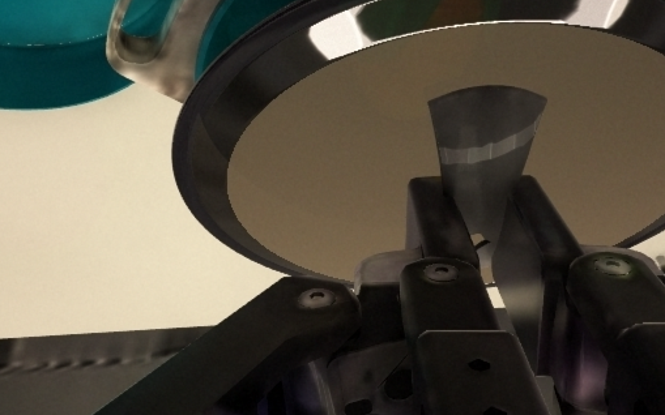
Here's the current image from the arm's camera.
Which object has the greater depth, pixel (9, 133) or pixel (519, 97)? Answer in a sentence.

Of pixel (9, 133) and pixel (519, 97), the one sitting further away is pixel (9, 133).

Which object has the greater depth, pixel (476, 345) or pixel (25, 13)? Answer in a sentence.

Of pixel (476, 345) and pixel (25, 13), the one sitting further away is pixel (25, 13).

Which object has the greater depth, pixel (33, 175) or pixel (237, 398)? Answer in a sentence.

Of pixel (33, 175) and pixel (237, 398), the one sitting further away is pixel (33, 175).

